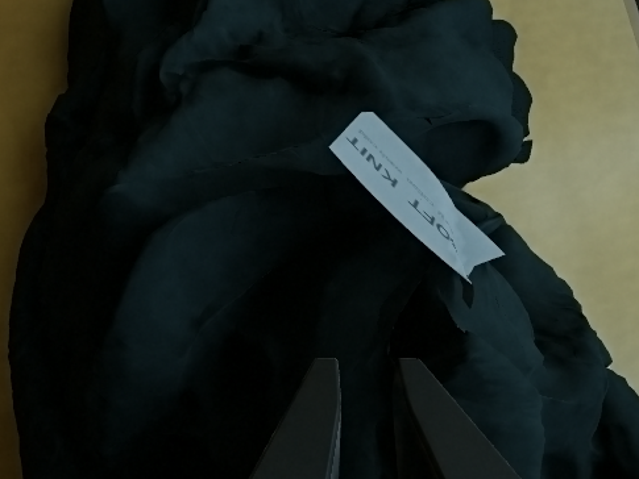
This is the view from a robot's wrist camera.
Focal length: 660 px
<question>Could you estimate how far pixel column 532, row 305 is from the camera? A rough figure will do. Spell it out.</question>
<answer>eighteen centimetres</answer>
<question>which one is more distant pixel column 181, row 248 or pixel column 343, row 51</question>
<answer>pixel column 343, row 51</answer>
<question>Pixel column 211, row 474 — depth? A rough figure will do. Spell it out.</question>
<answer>fifteen centimetres</answer>
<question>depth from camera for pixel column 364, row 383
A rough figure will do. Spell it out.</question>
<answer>thirteen centimetres</answer>
